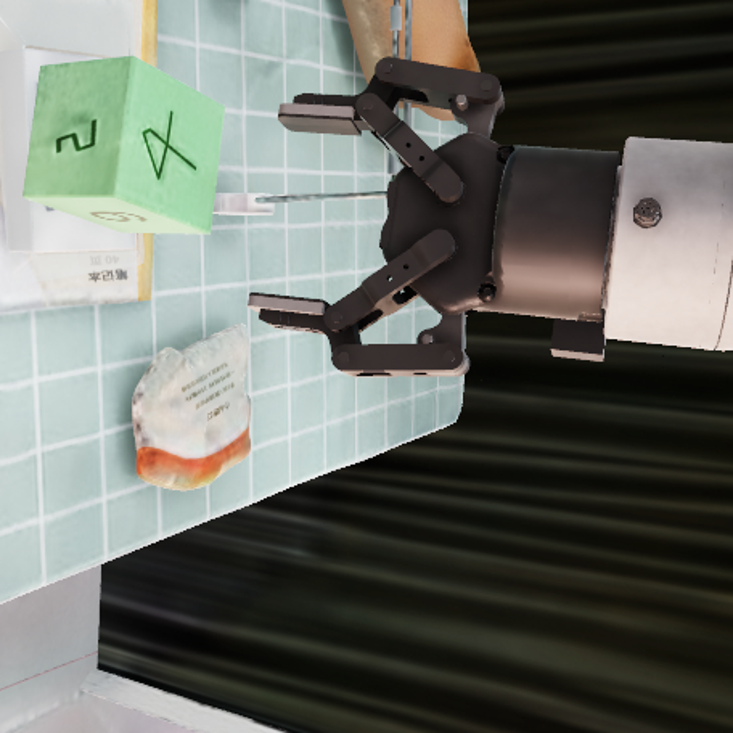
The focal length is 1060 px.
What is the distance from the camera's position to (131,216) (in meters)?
0.524

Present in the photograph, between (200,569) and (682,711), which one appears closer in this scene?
(682,711)

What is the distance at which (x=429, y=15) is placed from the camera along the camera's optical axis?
0.775m

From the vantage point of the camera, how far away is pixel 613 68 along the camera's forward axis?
1186 mm

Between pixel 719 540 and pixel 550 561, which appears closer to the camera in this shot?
pixel 719 540

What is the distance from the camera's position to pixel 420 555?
1.358m

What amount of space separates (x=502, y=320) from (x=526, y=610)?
0.346m

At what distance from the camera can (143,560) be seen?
1.600 meters

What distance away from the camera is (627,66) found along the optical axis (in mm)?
1178

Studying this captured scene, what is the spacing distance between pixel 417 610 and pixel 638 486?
0.333 m

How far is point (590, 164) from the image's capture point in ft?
1.469

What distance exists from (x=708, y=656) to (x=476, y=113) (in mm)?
876

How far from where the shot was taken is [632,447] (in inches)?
47.81

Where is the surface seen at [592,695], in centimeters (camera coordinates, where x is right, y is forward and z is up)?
(25.9, 124.7, -37.8)

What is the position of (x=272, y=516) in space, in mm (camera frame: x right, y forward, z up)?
(-130, 1474, -207)

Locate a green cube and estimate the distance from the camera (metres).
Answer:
(150, 134), 0.499 metres

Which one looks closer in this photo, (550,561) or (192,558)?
(550,561)

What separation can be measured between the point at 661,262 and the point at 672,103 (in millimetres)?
806
